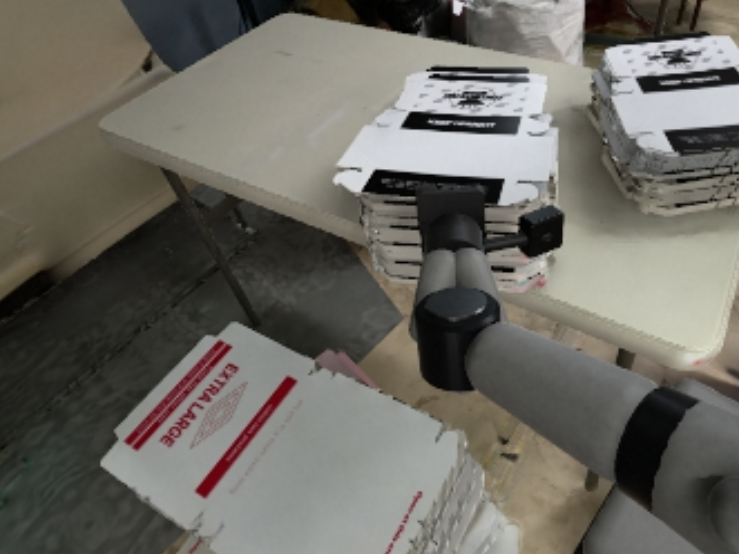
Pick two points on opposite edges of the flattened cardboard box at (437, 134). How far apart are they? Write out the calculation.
Physical size: about 26.2 cm
Edge pixels: (361, 128), (553, 145)
Size in pixels = sqrt((553 - 361)^2 + (145 - 128)^2) = 193 px
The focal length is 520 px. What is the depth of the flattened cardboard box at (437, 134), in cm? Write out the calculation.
Depth = focal length * physical size / size in pixels = 520 * 26.2 / 193 = 70.6 cm
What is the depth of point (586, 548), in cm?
98.2
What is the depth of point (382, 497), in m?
0.924
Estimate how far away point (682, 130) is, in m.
0.754
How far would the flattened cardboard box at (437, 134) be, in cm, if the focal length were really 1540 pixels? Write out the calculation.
Depth = focal length * physical size / size in pixels = 1540 * 26.2 / 193 = 209.1 cm
